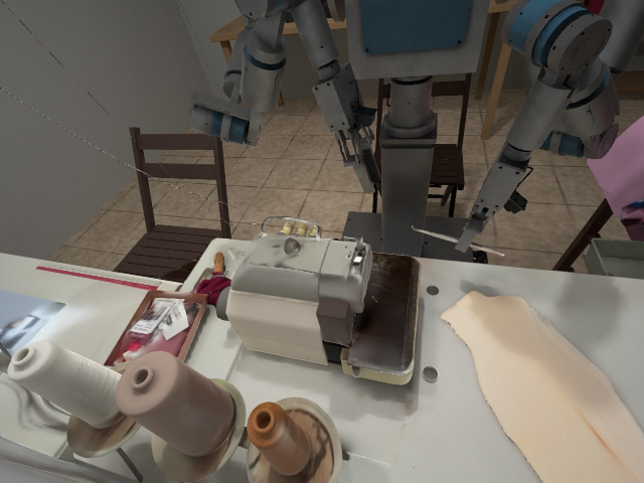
Estimate the real-world distance between the surface at (77,361) and the surface at (336,1). -> 77.7 centimeters
Estimate the real-world distance between the beige thread cone located at (181,411) and the surface at (564,29). -> 58.2 centimeters
Estimate the real-world distance between the surface at (622,138) and the surface at (26,300). -> 172.9 centimeters
Estimate the real-world distance between the surface at (553,85) and the surface at (434,155). -> 121.8 centimeters
What distance separates the beige thread cone located at (181,411) from the camera? -> 32.8 centimeters
